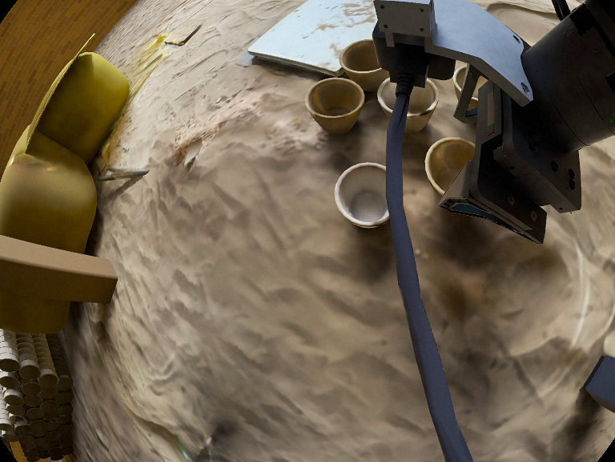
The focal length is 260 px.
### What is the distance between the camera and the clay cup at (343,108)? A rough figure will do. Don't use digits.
Eleven inches

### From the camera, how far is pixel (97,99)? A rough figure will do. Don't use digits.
Nineteen inches

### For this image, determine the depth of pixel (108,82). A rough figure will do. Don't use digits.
Nineteen inches

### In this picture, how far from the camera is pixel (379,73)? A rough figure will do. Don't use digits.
Nine inches

